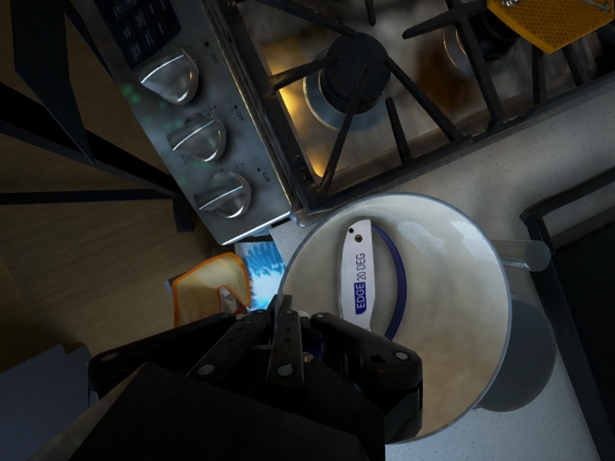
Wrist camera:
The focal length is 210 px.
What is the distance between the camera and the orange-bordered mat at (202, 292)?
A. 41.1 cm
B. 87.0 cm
B
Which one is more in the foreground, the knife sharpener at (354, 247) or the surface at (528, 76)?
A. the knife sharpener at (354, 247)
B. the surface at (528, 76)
A
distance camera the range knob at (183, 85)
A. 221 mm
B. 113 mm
A
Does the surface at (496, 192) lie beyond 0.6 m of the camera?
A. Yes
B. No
B
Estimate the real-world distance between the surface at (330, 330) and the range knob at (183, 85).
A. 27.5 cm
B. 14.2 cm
A
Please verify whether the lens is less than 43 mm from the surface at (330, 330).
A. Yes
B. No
B
